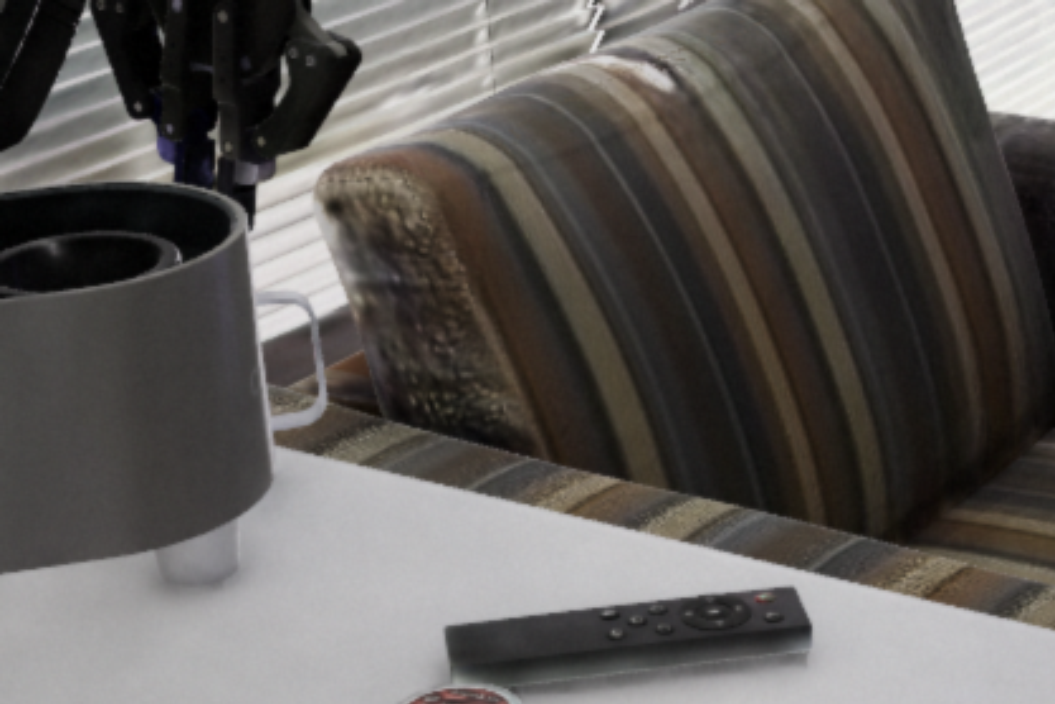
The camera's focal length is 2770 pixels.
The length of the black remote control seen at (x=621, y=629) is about 0.15 meters.
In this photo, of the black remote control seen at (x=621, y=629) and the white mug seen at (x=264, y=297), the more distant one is the white mug.
